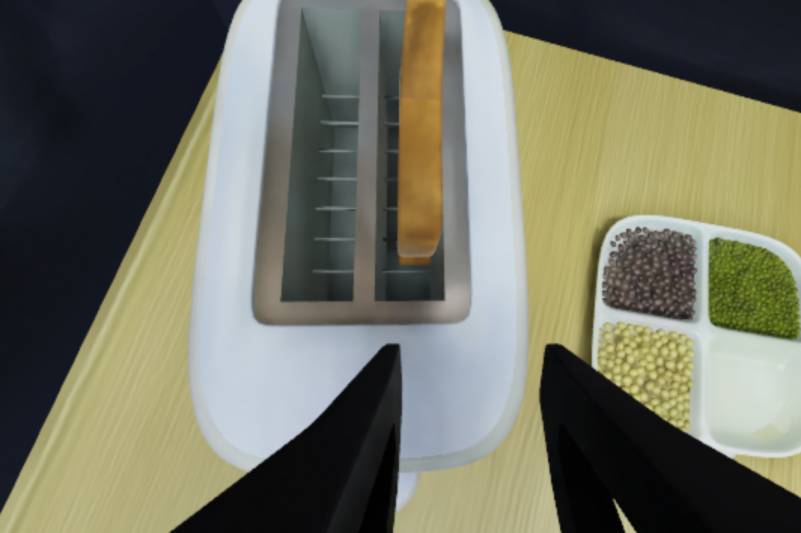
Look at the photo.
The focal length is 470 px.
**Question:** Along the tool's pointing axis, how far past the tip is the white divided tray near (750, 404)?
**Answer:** 17.3 centimetres.

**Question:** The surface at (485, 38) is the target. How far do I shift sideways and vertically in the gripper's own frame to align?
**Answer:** Right 1.4 centimetres / up 5.1 centimetres.

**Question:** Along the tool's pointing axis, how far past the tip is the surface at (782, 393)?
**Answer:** 17.8 centimetres.

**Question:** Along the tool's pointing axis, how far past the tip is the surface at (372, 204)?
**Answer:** 10.5 centimetres.

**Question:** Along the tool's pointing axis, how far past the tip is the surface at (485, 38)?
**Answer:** 15.9 centimetres.

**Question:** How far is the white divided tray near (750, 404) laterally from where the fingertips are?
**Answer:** Right 21.2 centimetres.

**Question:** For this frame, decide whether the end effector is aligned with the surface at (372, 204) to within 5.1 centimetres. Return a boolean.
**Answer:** True

